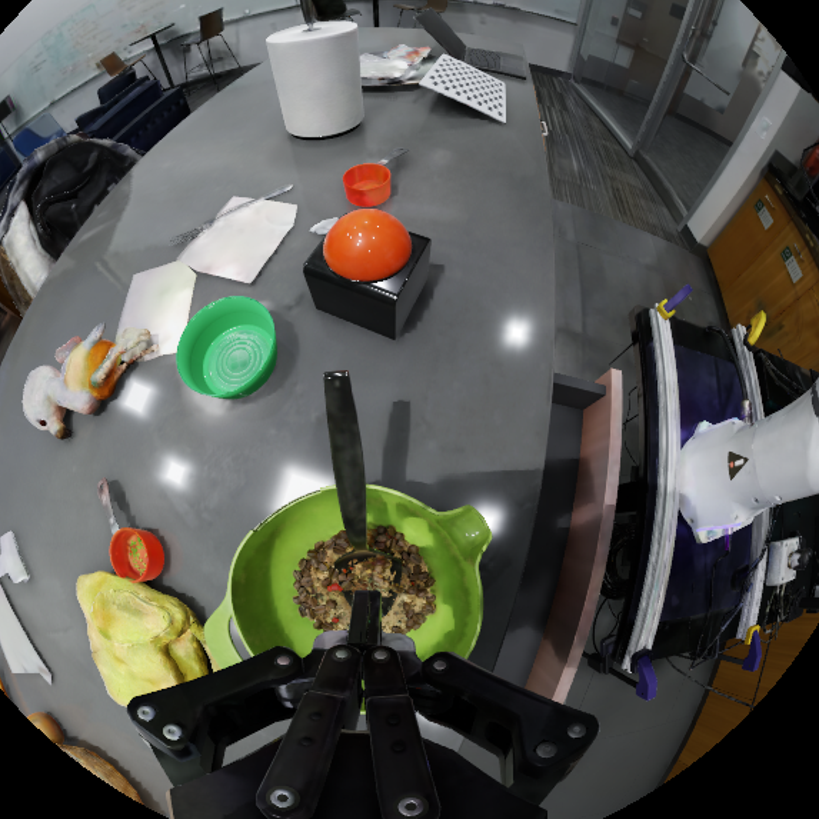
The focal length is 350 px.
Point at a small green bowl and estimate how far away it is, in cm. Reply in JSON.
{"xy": [243, 348], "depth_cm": 38.7}
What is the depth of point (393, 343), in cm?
38.6
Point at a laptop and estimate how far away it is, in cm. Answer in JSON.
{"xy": [499, 67], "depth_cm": 76.5}
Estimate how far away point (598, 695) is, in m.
0.739
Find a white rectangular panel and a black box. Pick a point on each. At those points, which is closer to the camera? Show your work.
White rectangular panel: pixel (462, 76), depth ≈ 65.1 cm
Black box: pixel (362, 285), depth ≈ 32.7 cm
Compare the depths: 32.7 < 65.1
Closer to the camera: black box
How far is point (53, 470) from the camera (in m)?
0.321
